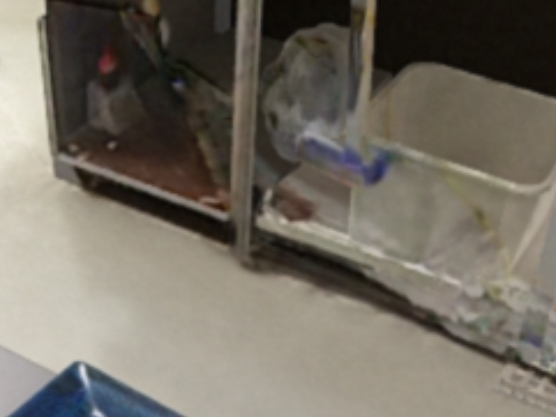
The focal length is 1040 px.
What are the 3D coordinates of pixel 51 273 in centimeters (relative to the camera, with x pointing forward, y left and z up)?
(182.3, 40.4, -11.5)

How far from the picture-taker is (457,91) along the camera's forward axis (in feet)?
5.986

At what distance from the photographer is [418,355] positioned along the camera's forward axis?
1.696 m

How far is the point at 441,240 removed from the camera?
1666mm

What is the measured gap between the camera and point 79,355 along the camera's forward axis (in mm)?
1645

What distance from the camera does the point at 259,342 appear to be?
170.1 cm

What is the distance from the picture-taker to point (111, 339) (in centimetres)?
168.3

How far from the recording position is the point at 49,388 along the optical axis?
1.922 feet

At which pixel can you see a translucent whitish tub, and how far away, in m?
(457, 137), 1.860 m

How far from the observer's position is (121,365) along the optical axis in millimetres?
1633
